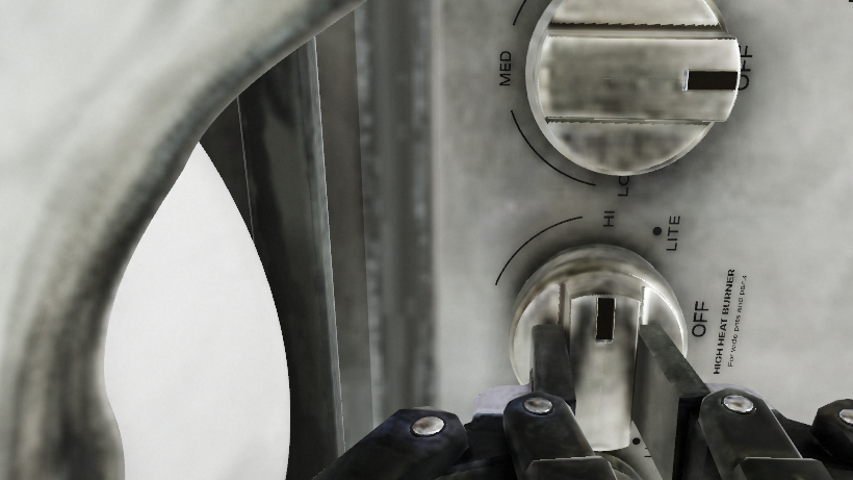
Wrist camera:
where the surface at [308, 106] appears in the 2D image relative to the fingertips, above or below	above
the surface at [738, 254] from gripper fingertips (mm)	49
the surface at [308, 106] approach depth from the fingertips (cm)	0.6
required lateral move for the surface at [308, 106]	left
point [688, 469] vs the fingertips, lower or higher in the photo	lower
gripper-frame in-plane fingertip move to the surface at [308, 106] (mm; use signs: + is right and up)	(-63, 58)
